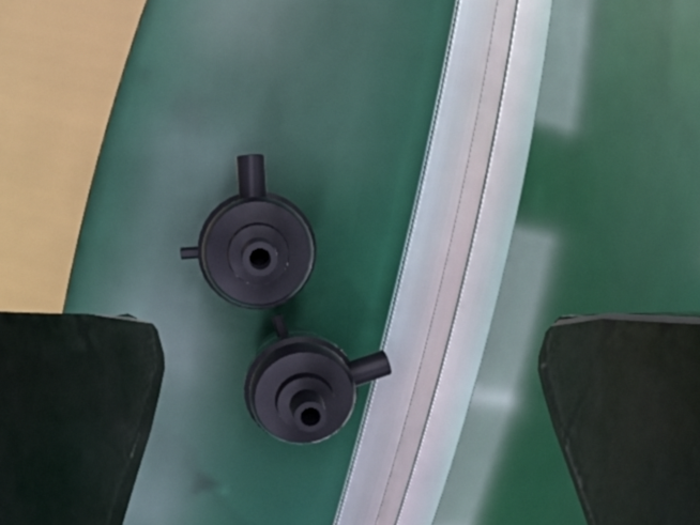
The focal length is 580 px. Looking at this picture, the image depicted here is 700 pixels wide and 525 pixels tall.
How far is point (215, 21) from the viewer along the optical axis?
0.614 feet

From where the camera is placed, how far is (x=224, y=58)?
18.9 centimetres

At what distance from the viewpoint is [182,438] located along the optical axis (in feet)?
0.66

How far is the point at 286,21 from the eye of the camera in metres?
0.19

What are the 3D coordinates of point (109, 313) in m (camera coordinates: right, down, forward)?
(-0.084, 0.020, 0.192)

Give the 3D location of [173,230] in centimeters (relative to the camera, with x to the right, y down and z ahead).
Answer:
(-6.0, -1.0, 19.3)

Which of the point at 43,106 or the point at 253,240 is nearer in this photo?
the point at 253,240

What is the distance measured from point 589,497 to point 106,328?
0.240 feet

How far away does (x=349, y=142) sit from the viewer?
201 mm

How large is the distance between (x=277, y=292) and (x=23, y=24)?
132mm

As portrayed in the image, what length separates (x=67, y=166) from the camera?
0.591ft

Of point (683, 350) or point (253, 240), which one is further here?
point (253, 240)

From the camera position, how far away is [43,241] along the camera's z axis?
7.15 inches

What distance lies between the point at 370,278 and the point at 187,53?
0.10 meters

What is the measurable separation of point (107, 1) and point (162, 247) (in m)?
0.09

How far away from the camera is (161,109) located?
18.7 centimetres

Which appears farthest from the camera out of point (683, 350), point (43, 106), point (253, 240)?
point (43, 106)

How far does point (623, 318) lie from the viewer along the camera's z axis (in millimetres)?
69

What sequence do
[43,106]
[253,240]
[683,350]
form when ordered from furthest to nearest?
[43,106]
[253,240]
[683,350]

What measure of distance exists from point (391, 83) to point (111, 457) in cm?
16.4

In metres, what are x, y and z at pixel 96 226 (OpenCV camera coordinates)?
(-0.087, -0.011, 0.188)

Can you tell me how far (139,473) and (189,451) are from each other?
0.02 metres
